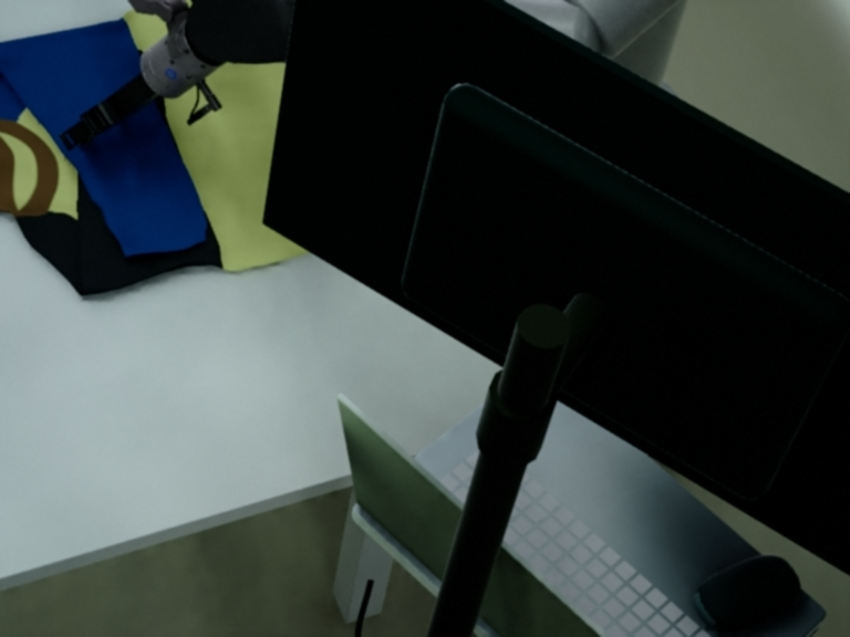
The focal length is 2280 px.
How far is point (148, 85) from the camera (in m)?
2.25
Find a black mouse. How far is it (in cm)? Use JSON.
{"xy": [758, 591], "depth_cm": 200.2}
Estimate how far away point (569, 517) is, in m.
2.05
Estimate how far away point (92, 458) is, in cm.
217.8
